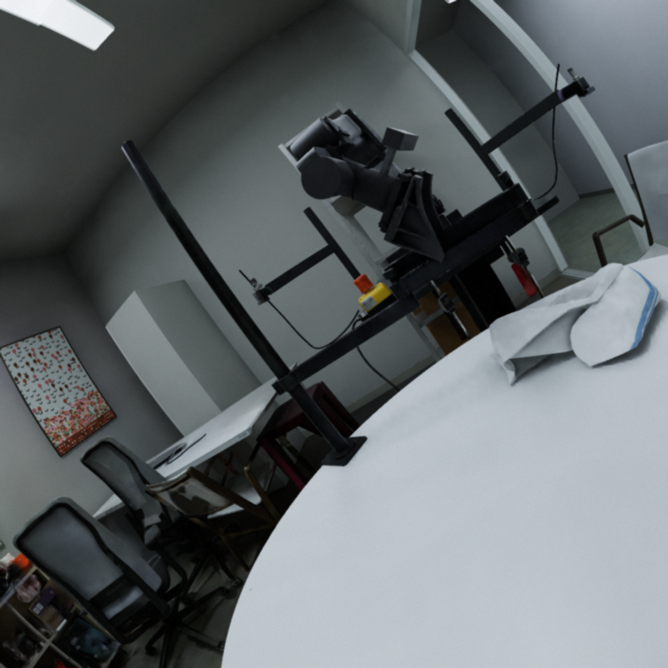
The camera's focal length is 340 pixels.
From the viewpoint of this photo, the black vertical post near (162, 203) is 0.549 m away.
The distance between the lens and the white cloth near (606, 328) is 0.336 m.
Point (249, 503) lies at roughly 1.326 m from the camera.
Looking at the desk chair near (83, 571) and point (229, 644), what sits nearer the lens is point (229, 644).
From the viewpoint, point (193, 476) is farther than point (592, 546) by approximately 1.031 m.
